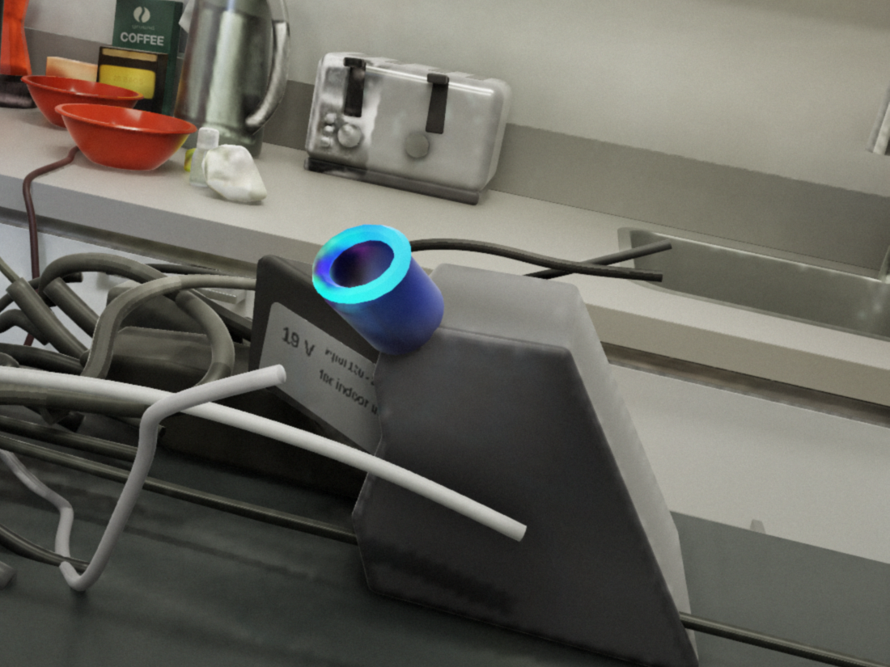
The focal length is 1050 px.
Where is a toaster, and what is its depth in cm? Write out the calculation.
Pixel: (370, 137)
Edges: (311, 107), (501, 145)
Size in the image = sqrt((501 - 311)**2 + (145 - 107)**2) = 194 px
Actual size ~ 26.9 cm
Distance = focal length * actual size / size in the image = 1050 * 26.9 / 194 = 145.6 cm
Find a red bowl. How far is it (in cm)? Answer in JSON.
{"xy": [87, 128], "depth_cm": 120.8}
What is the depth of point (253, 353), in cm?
39.7
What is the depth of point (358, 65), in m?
1.409
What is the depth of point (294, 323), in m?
0.392
